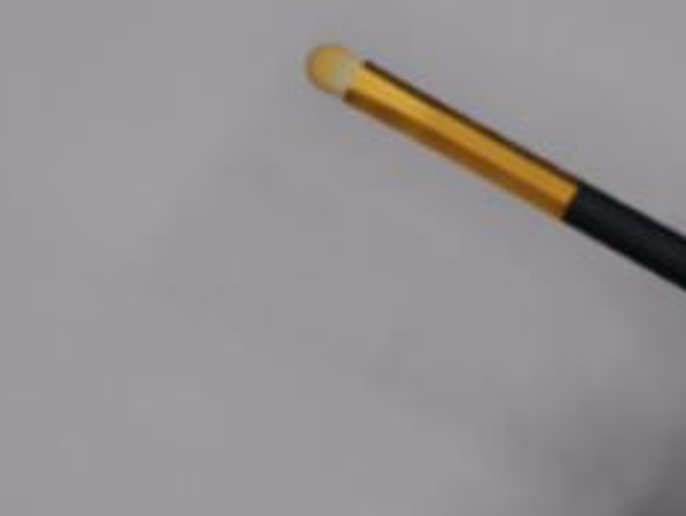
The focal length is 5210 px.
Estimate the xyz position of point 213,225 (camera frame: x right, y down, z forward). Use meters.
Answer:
(-0.020, -0.005, 0.804)

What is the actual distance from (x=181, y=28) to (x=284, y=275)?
1.89 inches

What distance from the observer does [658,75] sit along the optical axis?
0.817 metres

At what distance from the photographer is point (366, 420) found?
787 mm

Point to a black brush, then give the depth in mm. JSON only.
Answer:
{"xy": [413, 104], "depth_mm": 754}

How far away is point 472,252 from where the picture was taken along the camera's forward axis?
801 millimetres

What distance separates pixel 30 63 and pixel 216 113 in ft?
0.101

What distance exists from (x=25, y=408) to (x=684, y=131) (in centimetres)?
11.2

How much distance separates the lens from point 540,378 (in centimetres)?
79.0

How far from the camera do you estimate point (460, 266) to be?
800 mm

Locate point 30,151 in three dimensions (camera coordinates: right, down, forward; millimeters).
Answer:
(-49, -16, 811)

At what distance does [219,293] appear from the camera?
0.798m

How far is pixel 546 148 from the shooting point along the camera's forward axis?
810 mm

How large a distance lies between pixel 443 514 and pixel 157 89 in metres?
0.087

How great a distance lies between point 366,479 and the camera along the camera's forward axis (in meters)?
0.782
